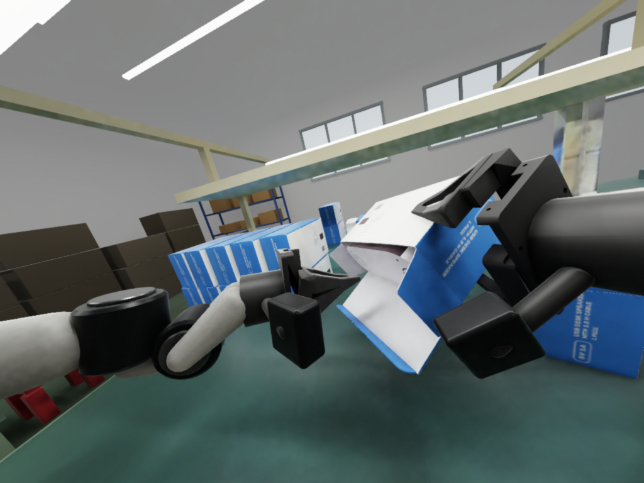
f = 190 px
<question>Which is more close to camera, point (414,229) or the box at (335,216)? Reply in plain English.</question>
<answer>Checking point (414,229) against the box at (335,216), the one with less depth is point (414,229).</answer>
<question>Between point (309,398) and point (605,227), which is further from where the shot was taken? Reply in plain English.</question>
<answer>As for point (605,227) and point (309,398), the farther away is point (309,398).</answer>
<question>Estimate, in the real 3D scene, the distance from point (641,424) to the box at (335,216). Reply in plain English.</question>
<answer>Straight-line distance, point (641,424) to the box at (335,216): 90.9 cm.</answer>
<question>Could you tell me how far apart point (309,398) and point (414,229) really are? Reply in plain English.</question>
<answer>The distance from point (309,398) to point (414,229) is 28.0 cm.</answer>
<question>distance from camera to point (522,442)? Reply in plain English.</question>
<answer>The camera sees point (522,442) at a depth of 18.5 cm.</answer>
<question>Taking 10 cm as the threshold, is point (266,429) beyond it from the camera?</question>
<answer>yep</answer>
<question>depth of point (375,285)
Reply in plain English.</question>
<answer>The photo places point (375,285) at a depth of 31.1 cm.</answer>
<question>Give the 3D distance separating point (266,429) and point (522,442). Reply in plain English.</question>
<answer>distance from point (266,429) to point (522,442) is roughly 28.5 cm</answer>
